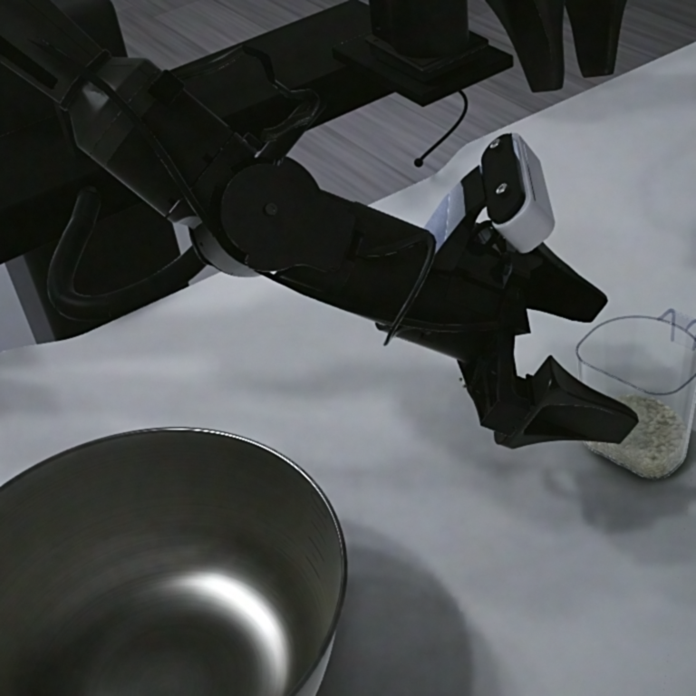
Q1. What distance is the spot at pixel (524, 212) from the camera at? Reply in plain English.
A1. The distance from the camera to the spot at pixel (524, 212) is 0.536 m.

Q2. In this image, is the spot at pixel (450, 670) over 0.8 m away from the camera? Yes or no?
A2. no

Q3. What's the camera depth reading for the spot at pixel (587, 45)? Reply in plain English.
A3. The distance between the camera and the spot at pixel (587, 45) comes out to 0.711 m.

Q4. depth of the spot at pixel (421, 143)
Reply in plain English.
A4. The z-distance from the camera to the spot at pixel (421, 143) is 2.476 m.

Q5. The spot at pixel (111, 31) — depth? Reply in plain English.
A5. From the viewpoint of this photo, the spot at pixel (111, 31) is 1.074 m away.

